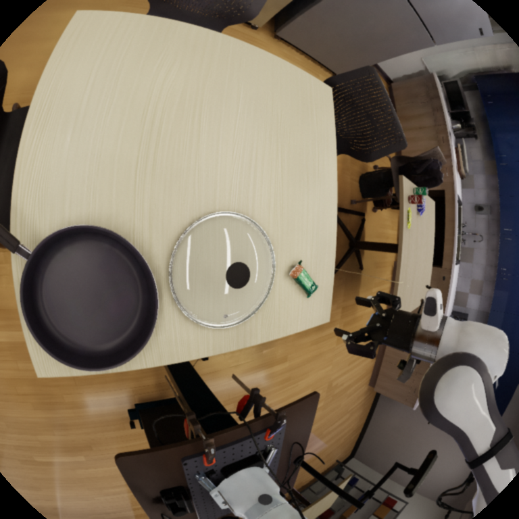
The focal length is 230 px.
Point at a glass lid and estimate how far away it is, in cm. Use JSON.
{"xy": [218, 255], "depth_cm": 48.7}
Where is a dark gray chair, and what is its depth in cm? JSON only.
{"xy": [366, 157], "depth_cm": 97.2}
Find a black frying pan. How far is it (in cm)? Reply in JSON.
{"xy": [106, 298], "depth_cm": 38.9}
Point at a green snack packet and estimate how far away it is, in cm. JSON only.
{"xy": [303, 282], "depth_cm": 66.2}
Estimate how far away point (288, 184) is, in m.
0.621
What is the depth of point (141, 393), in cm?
109.1
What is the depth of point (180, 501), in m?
0.313
